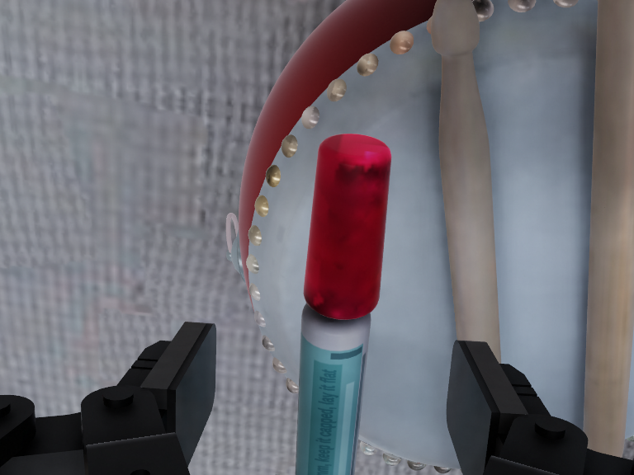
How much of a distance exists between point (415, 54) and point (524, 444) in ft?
0.450

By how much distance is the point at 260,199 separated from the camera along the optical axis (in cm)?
24.1

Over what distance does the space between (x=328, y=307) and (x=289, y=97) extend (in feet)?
0.380

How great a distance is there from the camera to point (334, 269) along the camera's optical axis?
143mm

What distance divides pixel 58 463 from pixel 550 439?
79mm

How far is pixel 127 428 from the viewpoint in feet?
0.337

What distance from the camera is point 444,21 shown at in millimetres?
181

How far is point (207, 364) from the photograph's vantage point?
0.147 m

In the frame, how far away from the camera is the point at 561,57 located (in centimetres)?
19.8

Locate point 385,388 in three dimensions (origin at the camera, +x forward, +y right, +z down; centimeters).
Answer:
(27.1, 2.8, 6.2)

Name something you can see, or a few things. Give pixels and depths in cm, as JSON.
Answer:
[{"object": "wooden drumstick", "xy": [618, 273], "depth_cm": 21.8}]

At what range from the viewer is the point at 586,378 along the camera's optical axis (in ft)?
0.827

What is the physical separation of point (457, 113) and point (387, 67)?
0.103ft

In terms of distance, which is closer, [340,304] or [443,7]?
[340,304]

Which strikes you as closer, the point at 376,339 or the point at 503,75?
the point at 503,75

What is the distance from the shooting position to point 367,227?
0.139m

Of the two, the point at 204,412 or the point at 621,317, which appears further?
the point at 621,317

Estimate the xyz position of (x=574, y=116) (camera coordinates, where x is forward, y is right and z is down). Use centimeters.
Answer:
(20.8, 8.1, -3.8)
